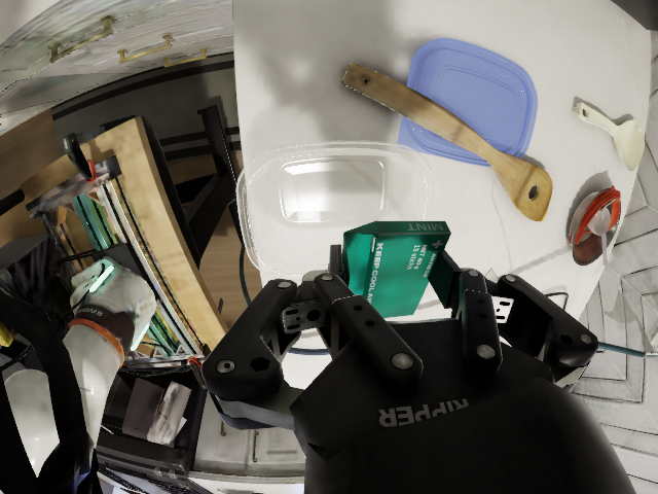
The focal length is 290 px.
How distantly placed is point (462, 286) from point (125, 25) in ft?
1.99

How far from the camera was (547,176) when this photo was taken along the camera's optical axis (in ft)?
0.88

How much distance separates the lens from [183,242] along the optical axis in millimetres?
516

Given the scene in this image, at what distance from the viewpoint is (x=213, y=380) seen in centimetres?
7.0

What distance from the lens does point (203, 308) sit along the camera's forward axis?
0.58 m

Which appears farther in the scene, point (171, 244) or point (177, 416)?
point (177, 416)

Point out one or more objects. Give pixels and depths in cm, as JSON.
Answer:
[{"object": "cream plastic rice spoon", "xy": [628, 142], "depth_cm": 25.2}, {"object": "cabinet door", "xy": [95, 83], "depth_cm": 69.7}, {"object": "wooden spatula", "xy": [523, 179], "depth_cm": 26.9}]

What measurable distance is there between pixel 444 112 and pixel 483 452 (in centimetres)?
26.5

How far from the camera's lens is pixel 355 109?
0.24 meters

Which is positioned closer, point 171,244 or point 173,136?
point 171,244

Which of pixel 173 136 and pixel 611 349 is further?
pixel 173 136

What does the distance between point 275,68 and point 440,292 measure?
0.22m

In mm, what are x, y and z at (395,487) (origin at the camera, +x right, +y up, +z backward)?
(10, -36, -32)

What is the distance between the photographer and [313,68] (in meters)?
0.22

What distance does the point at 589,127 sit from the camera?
252 millimetres

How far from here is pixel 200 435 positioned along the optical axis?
0.98 metres

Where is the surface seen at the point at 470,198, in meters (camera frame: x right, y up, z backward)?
(0.159, 0.055, -0.295)

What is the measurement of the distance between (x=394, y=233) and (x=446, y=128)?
0.17m
